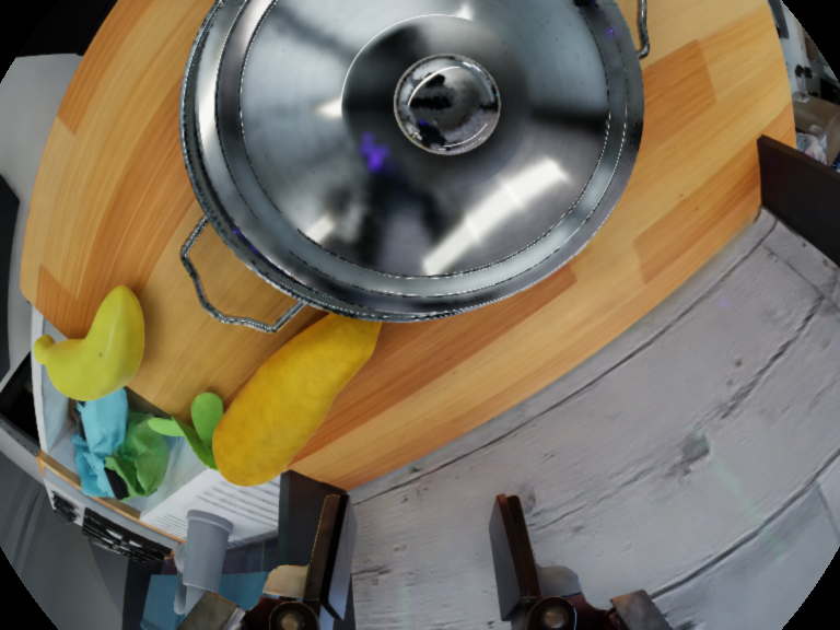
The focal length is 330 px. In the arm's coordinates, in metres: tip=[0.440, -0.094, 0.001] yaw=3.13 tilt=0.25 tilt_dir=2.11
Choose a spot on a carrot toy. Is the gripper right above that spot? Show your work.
Carrot toy: pixel (270, 416)
Spot straight below the gripper: (405, 379)
Error right in the picture ≈ -0.050 m
Error up in the picture ≈ 0.016 m (measured parallel to the ground, though from here the point appears below the landing spot)
Picture right, in the arm's axes = (cos(yaw), sin(yaw)) = (cos(3.13), sin(3.13)) = (-1.000, 0.012)
Picture up, in the arm's axes = (-sin(yaw), cos(yaw)) = (-0.012, -1.000)
Move = error right · picture right + error up · picture up = -0.050 · (-1.000, 0.012) + 0.016 · (-0.012, -1.000) = (0.050, -0.017) m
Goal = tip + move = (0.440, -0.094) + (0.050, -0.017) = (0.490, -0.111) m
Length of the move = √(0.050² + (-0.017)²) = 0.053 m
Lined up (within 0.02 m)? 0.053 ≥ 0.02, so no
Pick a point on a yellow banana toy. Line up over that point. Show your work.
Yellow banana toy: pixel (109, 365)
Spot straight below the gripper: (405, 379)
Error right in the picture ≈ -0.114 m
Error up in the picture ≈ 0.041 m
Picture right, in the arm's axes = (cos(yaw), sin(yaw)) = (cos(3.13), sin(3.13)) = (-1.000, 0.012)
Picture up, in the arm's axes = (-sin(yaw), cos(yaw)) = (-0.012, -1.000)
Move = error right · picture right + error up · picture up = -0.114 · (-1.000, 0.012) + 0.041 · (-0.012, -1.000) = (0.114, -0.042) m
Goal = tip + move = (0.440, -0.094) + (0.114, -0.042) = (0.554, -0.136) m
Length of the move = √(0.114² + (-0.042)²) = 0.121 m
Already lined up (within 0.02 m)? 0.121 ≥ 0.02, so no
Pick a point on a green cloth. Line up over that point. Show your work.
Green cloth: pixel (144, 456)
Spot straight below the gripper: (405, 379)
Error right in the picture ≈ -0.254 m
Error up in the picture ≈ -0.133 m
Picture right, in the arm's axes = (cos(yaw), sin(yaw)) = (cos(3.13), sin(3.13)) = (-1.000, 0.012)
Picture up, in the arm's axes = (-sin(yaw), cos(yaw)) = (-0.012, -1.000)
Move = error right · picture right + error up · picture up = -0.254 · (-1.000, 0.012) + (-0.133) · (-0.012, -1.000) = (0.256, 0.130) m
Goal = tip + move = (0.440, -0.094) + (0.256, 0.130) = (0.696, 0.036) m
Length of the move = √(0.256² + 0.130²) = 0.287 m
Already lined up (within 0.02 m)? 0.287 ≥ 0.02, so no
